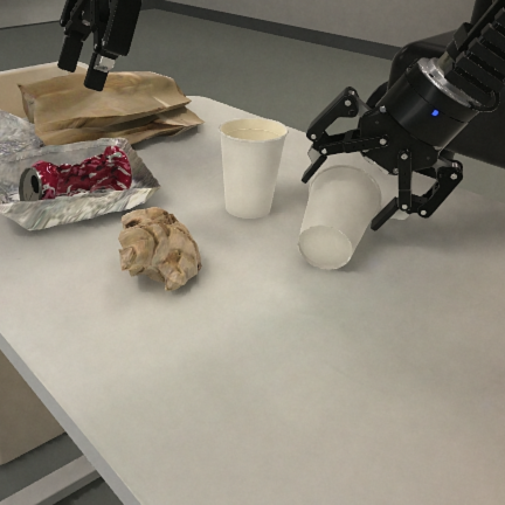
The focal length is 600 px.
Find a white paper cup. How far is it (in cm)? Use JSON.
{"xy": [337, 230], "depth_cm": 59.5}
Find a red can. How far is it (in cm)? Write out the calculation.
Location: (54, 178)
Edge pixels: (20, 179), (132, 166)
Size in the image = √((132 − 20)² + (179 − 166)²) = 113 px
Actual size ≈ 13.6 cm
Distance = focal length × actual size ÷ size in the image = 600 × 13.6 ÷ 113 = 72.2 cm
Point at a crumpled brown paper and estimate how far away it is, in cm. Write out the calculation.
Location: (144, 251)
Edge pixels: (120, 232), (202, 264)
Size in the image = √((202 − 120)² + (264 − 232)²) = 88 px
Actual size ≈ 9.1 cm
Distance = focal length × actual size ÷ size in the image = 600 × 9.1 ÷ 88 = 62.0 cm
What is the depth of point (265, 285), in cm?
59.9
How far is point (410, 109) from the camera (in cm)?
54.3
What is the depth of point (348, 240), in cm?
59.0
